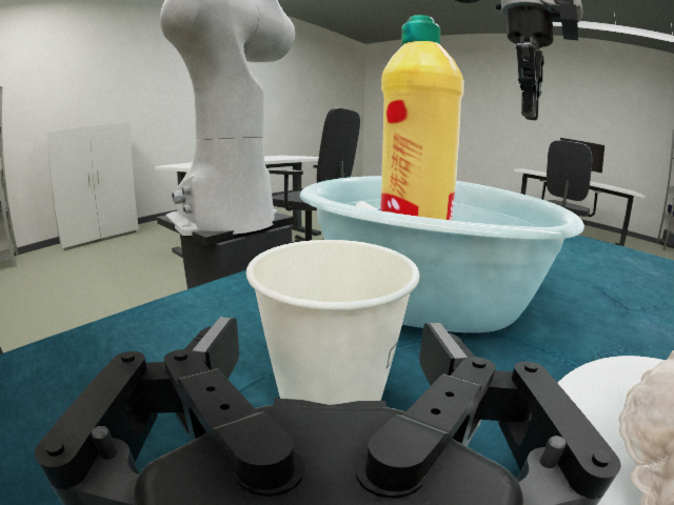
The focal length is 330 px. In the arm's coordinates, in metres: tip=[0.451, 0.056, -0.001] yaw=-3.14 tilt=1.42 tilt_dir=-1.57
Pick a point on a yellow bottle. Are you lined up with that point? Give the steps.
Yellow bottle: pixel (423, 86)
Where the gripper would land if lowered straight down: (329, 404)
Offset right in the image ≈ 0.059 m
Offset up in the image ≈ 0.090 m
Image right, in the arm's axes = (cos(yaw), sin(yaw)) = (cos(-3.14), sin(-3.14)) = (-1.000, -0.002)
Image up, in the arm's axes = (-sin(yaw), cos(yaw)) = (0.002, -1.000)
Move = offset right × image right + offset up × image up = 0.059 × (-1.000, -0.002) + 0.090 × (0.002, -1.000) = (-0.059, -0.090) m
New position = tip + move = (0.451, 0.056) + (-0.059, -0.090) = (0.392, -0.034) m
Length of the move = √((-0.059)² + (-0.090)²) = 0.108 m
Lined up (within 0.02 m)? 0.108 ≥ 0.02, so no
